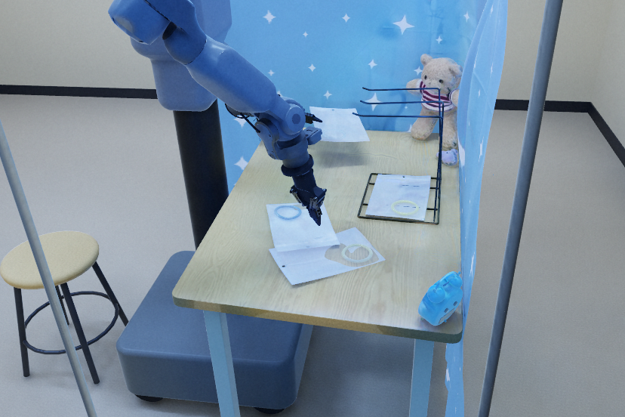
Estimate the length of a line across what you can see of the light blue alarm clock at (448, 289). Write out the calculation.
Actual size ≈ 12.0 cm
Edge pixels: (428, 321), (460, 271)
Size in the image = √((460 - 428)² + (321 - 271)²) = 59 px
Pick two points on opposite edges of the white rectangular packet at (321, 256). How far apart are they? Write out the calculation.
Actual size ≈ 23.7 cm
Edge pixels: (279, 267), (371, 244)
Size in the image = √((371 - 279)² + (267 - 244)²) = 95 px
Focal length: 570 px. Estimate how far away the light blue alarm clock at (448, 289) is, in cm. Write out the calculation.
Depth = focal length × actual size / size in the image = 570 × 12.0 / 59 = 115.9 cm
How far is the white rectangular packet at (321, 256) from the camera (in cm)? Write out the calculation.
Depth = focal length × actual size / size in the image = 570 × 23.7 / 95 = 142.2 cm
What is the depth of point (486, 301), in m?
2.36
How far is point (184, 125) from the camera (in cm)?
162.1
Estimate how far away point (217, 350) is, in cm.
140.1
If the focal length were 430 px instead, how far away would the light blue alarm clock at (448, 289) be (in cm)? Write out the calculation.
Depth = focal length × actual size / size in the image = 430 × 12.0 / 59 = 87.5 cm
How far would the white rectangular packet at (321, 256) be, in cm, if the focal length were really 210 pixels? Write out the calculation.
Depth = focal length × actual size / size in the image = 210 × 23.7 / 95 = 52.4 cm
